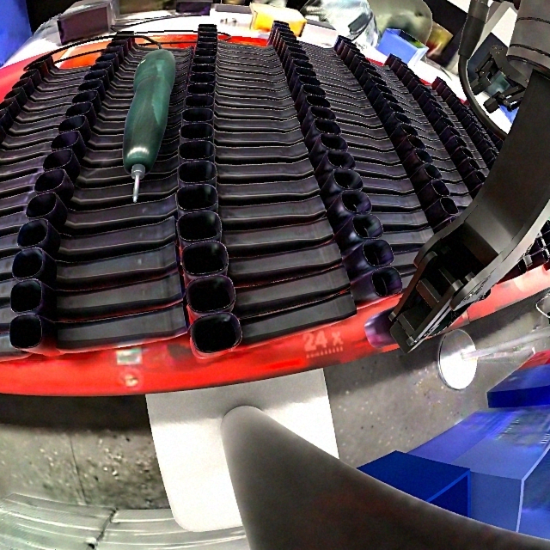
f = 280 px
The surface at column 207, row 144 — depth? -> Approx. 226 millimetres.
Estimate the camera's range to the surface at column 354, row 325. -> Approx. 252 millimetres.
What's the depth to the surface at column 293, row 83? -> Approx. 322 millimetres.
I wonder if the surface at column 234, row 499 is further away from the camera than the surface at column 5, row 265. Write 1 for yes and 0 for no. -> 1
Which would the camera see as farther away: the surface at column 369, row 376 or the surface at column 292, row 315? -> The surface at column 369, row 376.
